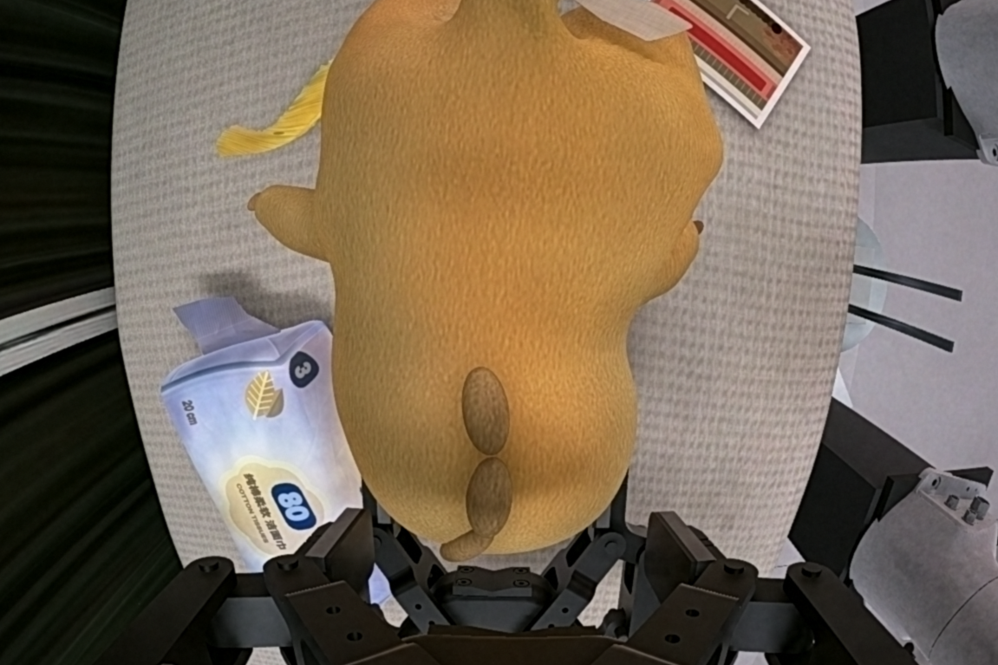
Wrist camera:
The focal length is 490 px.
If the hand keeps moving straight where it points, how far until the fingertips are level with the yellow feather shuttlecock toy at [273, 139]?
Close to 15.9 centimetres.
how far to strafe and how far to raise or lower to aim at the yellow feather shuttlecock toy at [273, 139]
Roughly 16.3 centimetres to the left and 20.1 centimetres up.
Which is closest to the gripper fingers — the point at [923, 569] or the point at [745, 63]?
Looks like the point at [745, 63].
Shift the hand to face the point at [264, 236]: how much over and up or down?
I'd say 17.5 centimetres to the left and 13.4 centimetres up.
fingertips to the point at [264, 236], forward component along the gripper's axis only?
About 17.7 centimetres along the axis.
